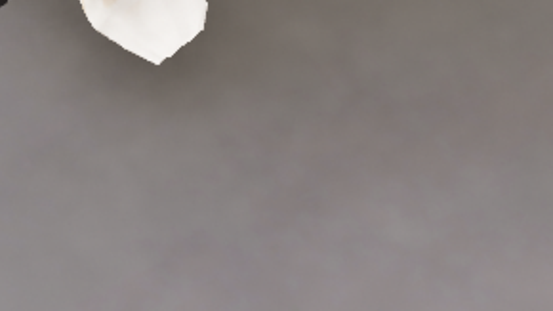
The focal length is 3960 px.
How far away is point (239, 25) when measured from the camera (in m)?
0.510

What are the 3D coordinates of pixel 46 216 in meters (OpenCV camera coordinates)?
(-0.028, 0.007, 0.486)

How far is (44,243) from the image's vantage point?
19.04 inches

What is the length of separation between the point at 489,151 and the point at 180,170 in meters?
0.039

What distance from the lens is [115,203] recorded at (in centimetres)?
48.9

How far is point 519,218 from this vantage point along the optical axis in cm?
49.2

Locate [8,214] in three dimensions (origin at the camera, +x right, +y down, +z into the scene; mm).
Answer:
(-33, 7, 486)

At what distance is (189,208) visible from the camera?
0.489m

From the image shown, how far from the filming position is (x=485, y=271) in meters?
0.486

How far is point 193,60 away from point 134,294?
0.039 meters

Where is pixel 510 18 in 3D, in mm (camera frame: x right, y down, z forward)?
(30, -18, 514)

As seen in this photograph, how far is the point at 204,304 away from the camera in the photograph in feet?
1.572

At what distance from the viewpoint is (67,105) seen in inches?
19.63

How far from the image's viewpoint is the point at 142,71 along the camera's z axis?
1.651 ft
